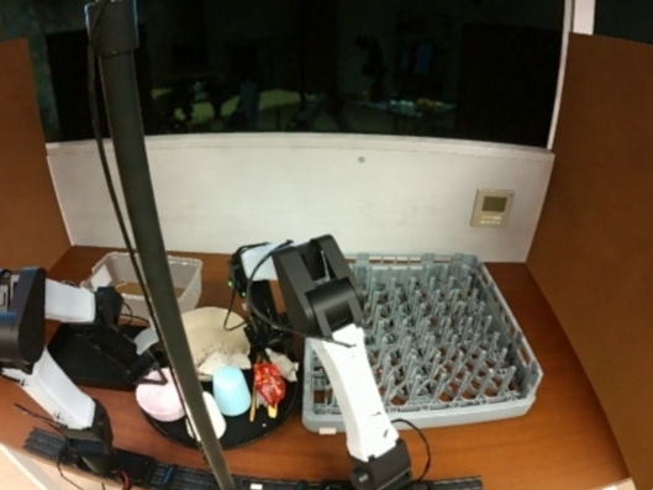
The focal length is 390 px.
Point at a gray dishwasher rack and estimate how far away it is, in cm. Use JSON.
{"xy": [458, 268], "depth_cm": 107.3}
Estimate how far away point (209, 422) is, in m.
0.433
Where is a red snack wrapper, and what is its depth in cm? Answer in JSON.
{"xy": [267, 383], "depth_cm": 77.2}
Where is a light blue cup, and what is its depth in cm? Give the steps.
Pixel: (225, 384)
Edge pixels: (213, 390), (248, 390)
Apparent size = 248 - 213 = 35 px
Actual size ~ 6.8 cm
Depth = focal length * actual size / apparent size = 390 * 6.8 / 35 = 75.8 cm
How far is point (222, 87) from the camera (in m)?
1.049
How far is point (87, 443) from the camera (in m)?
0.551
